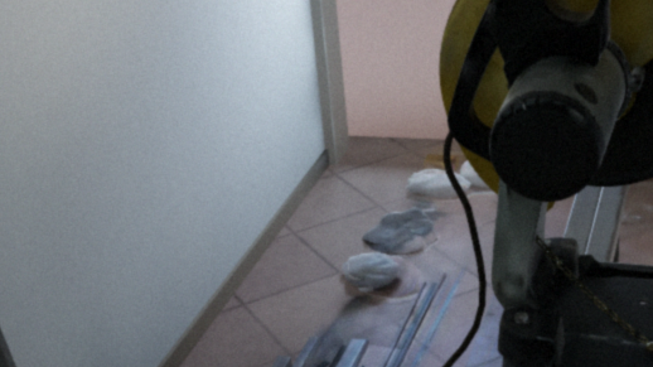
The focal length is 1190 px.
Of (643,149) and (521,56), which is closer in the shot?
(521,56)

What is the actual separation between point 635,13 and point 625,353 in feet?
1.114

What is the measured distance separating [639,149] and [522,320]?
230 mm

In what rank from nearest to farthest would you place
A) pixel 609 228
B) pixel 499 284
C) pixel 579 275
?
pixel 499 284 < pixel 579 275 < pixel 609 228

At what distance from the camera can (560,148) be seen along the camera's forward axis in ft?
3.452

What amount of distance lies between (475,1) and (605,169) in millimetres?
231

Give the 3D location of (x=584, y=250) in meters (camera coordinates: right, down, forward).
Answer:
(0.327, 0.085, 1.520)

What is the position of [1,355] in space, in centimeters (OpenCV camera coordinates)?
(-53.6, 28.3, 195.8)

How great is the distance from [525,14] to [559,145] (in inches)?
5.78

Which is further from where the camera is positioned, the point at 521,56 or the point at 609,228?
the point at 609,228

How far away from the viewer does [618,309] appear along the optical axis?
4.170ft

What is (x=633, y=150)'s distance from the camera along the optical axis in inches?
49.97

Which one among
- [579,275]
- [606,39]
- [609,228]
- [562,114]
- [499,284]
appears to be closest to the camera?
[562,114]

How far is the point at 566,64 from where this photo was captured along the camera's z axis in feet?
3.642

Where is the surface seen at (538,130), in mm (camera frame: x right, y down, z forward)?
(187, -47, 1051)

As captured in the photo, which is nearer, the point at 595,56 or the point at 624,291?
the point at 595,56

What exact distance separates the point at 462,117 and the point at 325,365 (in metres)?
1.765

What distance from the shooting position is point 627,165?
50.36 inches

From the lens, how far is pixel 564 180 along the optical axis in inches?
41.92

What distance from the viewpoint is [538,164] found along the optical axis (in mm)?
1066

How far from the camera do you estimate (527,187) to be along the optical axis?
3.545ft

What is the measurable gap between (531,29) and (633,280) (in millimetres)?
349

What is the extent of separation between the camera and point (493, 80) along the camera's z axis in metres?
1.273
